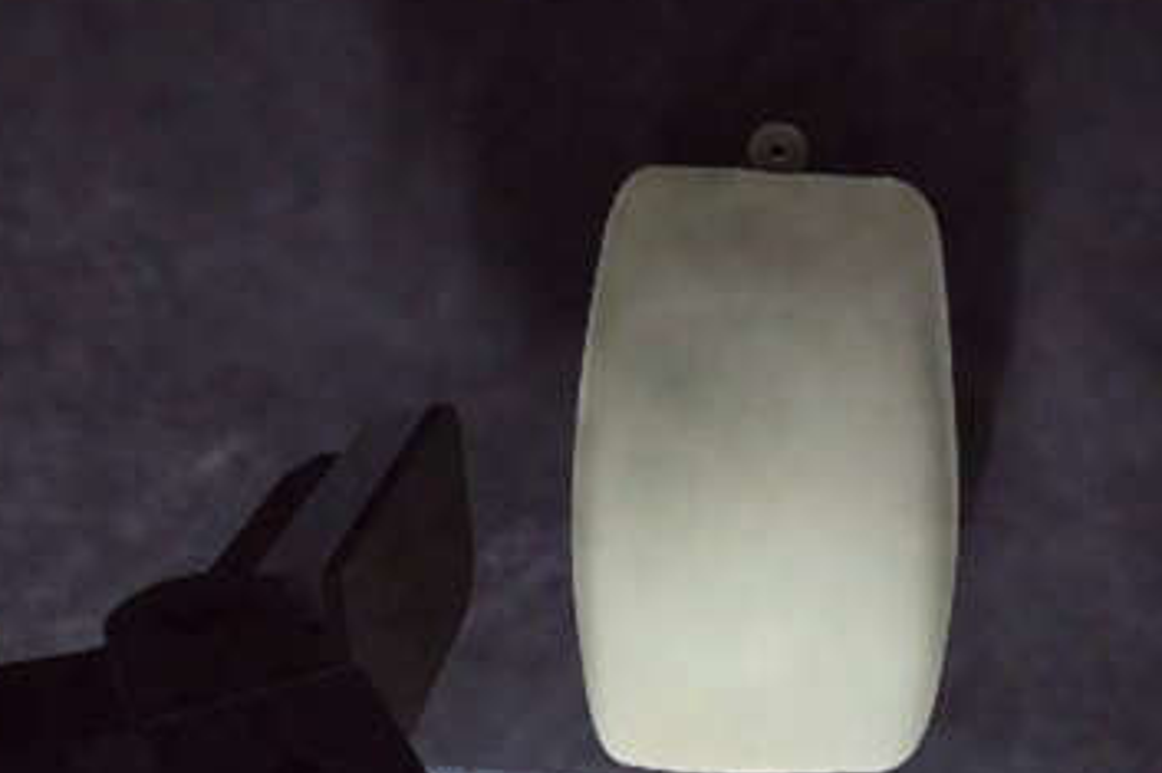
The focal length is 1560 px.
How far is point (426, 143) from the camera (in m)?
0.171
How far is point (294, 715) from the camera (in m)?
0.087
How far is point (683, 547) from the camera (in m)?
0.139
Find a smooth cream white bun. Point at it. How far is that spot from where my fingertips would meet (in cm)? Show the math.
Where the fingertips would meet: pixel (823, 488), depth ≈ 15.4 cm
Smooth cream white bun: pixel (745, 291), depth ≈ 14.2 cm
Ahead = object depth - fingertip depth = 14.2 - 15.4 = -1.2 cm
Right of the fingertips ≈ -0.7 cm
Down from the fingertips ≈ -1.9 cm
Straight-line distance = √(ahead² + right² + down²) = √((-1.2)² + (-0.7)² + (-1.9)²) = 2.4 cm
